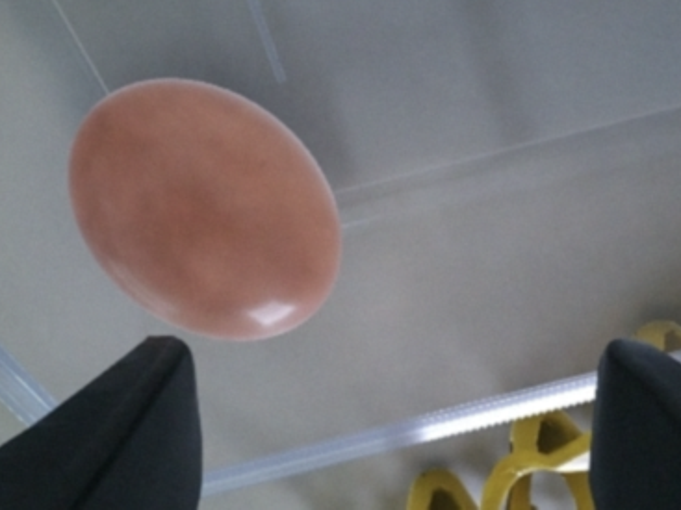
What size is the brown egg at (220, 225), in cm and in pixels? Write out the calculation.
Real span: about 5.3 cm
Edges: (98, 103), (311, 316)
Span in the image = sqrt((311 - 98)^2 + (316 - 103)^2) = 301 px
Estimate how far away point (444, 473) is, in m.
0.259
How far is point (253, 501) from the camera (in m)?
0.264
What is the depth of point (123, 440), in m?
0.069
